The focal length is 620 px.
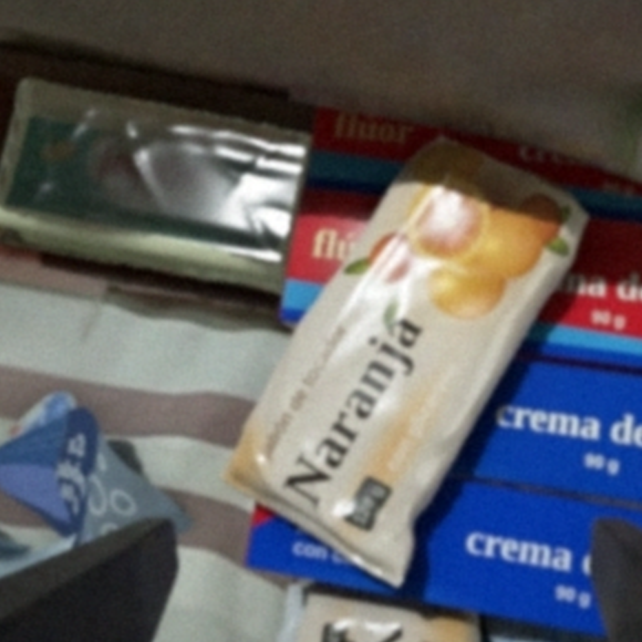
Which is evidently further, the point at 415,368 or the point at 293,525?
the point at 293,525

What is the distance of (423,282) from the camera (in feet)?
0.512

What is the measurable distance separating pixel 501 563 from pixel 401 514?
0.036 meters

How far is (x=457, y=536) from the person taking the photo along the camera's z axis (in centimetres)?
16.3

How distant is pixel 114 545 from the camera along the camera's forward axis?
0.289 ft

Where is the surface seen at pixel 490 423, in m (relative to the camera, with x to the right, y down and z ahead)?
(0.049, 0.029, 0.168)

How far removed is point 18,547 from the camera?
0.219 meters

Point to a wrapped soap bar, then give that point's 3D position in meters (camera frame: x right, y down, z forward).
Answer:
(240, 175), at (-0.027, -0.052, 0.244)

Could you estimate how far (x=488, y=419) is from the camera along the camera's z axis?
0.168 meters

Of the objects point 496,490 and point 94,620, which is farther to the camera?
point 496,490

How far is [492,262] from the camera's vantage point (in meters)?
0.153

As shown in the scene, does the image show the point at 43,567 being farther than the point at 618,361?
No

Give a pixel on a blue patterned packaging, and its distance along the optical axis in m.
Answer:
[49,446], 0.247 m

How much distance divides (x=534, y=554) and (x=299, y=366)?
82 mm

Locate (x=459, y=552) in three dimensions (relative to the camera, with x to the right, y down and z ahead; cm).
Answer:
(3.9, 6.4, 16.2)

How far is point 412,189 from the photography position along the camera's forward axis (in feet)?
0.539

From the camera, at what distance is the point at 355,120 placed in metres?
0.204

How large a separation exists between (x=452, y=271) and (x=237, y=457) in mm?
73

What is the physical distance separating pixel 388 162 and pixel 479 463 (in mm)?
97
